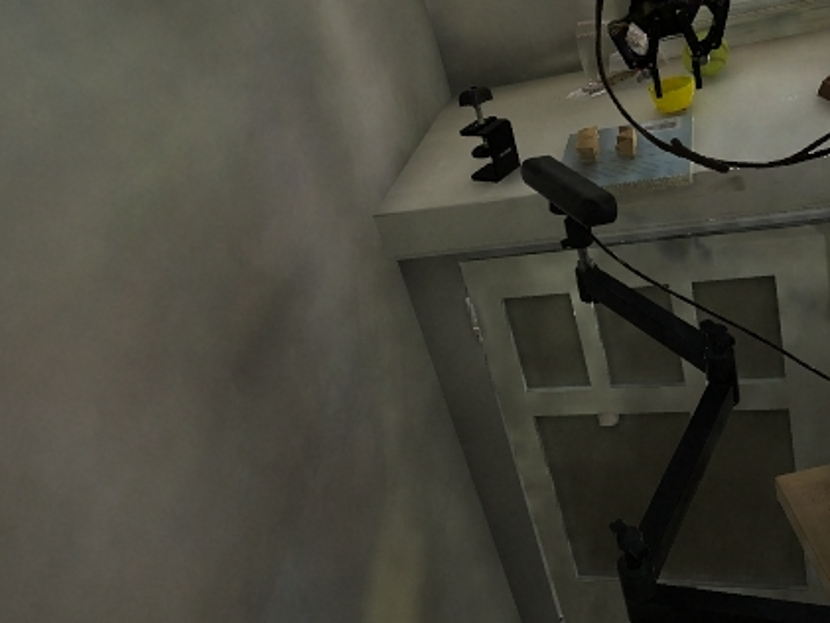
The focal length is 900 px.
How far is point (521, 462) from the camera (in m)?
1.411
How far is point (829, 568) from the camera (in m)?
0.809
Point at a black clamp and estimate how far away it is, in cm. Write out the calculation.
Position in the image: (509, 162)
Opposite edges: (474, 85), (499, 181)
Size in the image = sqrt((499 - 474)^2 + (181 - 85)^2) = 99 px
Actual size ≈ 12.7 cm
Distance from the camera = focal length * actual size / size in the image = 900 * 12.7 / 99 = 115.5 cm
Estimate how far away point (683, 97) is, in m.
1.198
